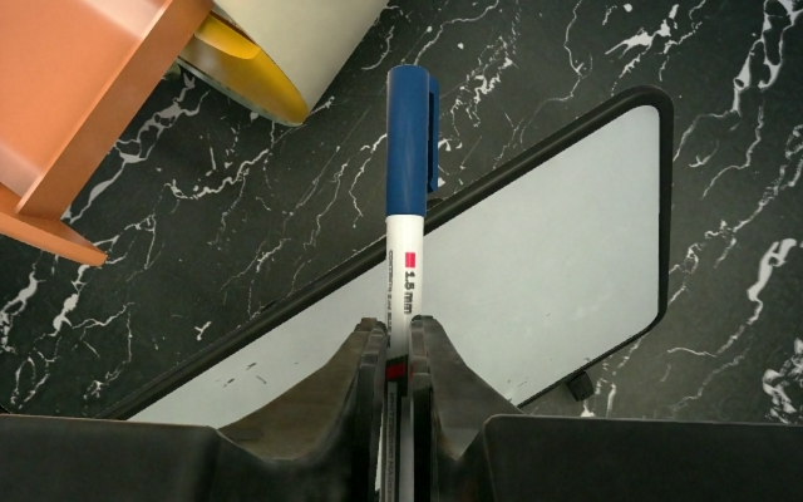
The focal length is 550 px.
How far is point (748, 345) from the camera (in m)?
0.389
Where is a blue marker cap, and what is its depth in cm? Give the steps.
Position in the image: (412, 165)
Opposite edges: (411, 214), (413, 65)
Apparent size = √((413 − 411)² + (214 − 65)²) = 149 px
Actual size ≈ 4.0 cm
Distance = focal length × actual size / apparent size = 550 × 4.0 / 149 = 14.8 cm
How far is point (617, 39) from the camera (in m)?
0.408
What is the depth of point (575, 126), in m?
0.204
